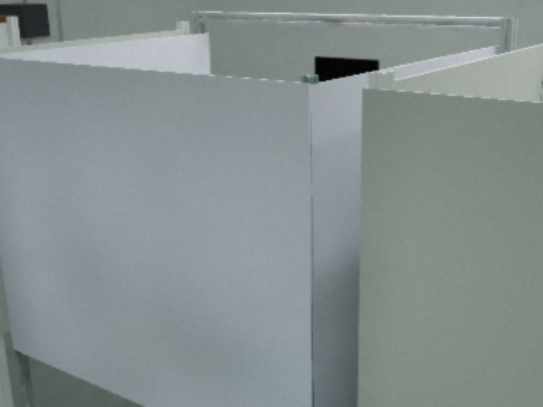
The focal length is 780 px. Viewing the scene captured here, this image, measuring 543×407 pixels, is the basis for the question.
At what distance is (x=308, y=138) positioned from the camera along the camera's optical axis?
168.1cm

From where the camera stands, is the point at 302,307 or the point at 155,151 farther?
the point at 155,151

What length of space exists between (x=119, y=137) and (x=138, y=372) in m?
0.698

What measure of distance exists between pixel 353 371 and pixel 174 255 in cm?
55.6

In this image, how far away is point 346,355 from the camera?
1.954 meters

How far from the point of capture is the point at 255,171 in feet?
5.887

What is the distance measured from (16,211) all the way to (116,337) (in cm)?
52.7

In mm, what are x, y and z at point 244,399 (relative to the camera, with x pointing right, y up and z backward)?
(-70, -511, -2007)

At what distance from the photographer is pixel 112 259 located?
7.230 feet

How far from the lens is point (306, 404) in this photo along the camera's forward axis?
6.154ft

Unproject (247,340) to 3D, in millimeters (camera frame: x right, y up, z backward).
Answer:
(-61, -345, -1947)

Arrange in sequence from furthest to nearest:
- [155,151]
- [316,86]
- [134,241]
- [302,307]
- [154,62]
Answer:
[154,62], [134,241], [155,151], [302,307], [316,86]

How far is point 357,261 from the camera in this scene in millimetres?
1928

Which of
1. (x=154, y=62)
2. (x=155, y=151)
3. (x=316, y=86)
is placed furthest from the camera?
(x=154, y=62)

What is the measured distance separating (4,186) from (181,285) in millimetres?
763

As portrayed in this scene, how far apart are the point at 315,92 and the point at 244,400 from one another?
0.842m

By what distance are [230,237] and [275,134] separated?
0.307 metres

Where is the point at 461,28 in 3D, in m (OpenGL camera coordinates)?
(0.605, 0.556, -2.478)

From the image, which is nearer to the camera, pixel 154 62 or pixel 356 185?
pixel 356 185

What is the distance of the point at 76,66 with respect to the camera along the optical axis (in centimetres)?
209.2

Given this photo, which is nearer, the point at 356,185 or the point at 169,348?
the point at 356,185

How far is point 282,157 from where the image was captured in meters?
1.736

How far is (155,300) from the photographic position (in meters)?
2.130
